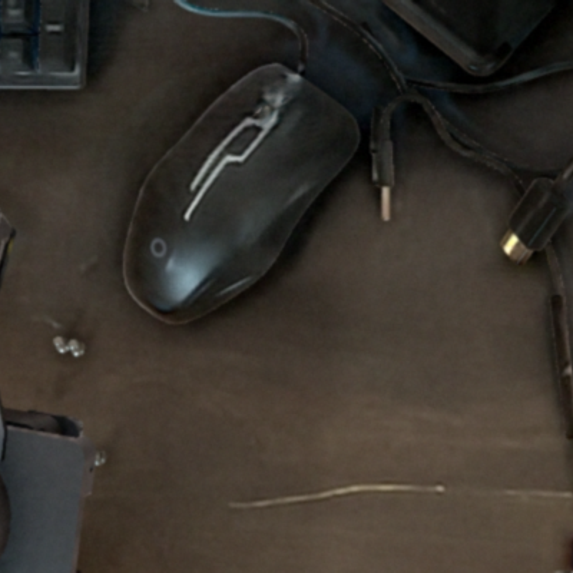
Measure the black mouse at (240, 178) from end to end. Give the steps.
Actual size: about 12.2 cm
Opposite edges: (144, 308), (311, 83)
Apparent size = sqrt((311 - 144)^2 + (308 - 83)^2) = 280 px
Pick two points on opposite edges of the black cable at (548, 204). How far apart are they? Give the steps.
Actual size: about 1.9 cm
Opposite edges: (528, 190), (565, 215)
Apparent size = sqrt((565 - 528)^2 + (215 - 190)^2) = 45 px
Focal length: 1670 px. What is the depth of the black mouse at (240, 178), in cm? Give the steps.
Depth = focal length * actual size / apparent size = 1670 * 12.2 / 280 = 72.8 cm
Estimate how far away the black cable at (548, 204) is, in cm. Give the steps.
Depth = focal length * actual size / apparent size = 1670 * 1.9 / 45 = 70.5 cm
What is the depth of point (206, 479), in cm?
70.9
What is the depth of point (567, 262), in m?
0.70
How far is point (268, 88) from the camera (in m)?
0.73
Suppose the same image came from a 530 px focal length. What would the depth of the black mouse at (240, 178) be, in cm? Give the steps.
Depth = focal length * actual size / apparent size = 530 * 12.2 / 280 = 23.1 cm
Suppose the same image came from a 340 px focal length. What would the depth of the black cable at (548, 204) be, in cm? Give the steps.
Depth = focal length * actual size / apparent size = 340 * 1.9 / 45 = 14.4 cm
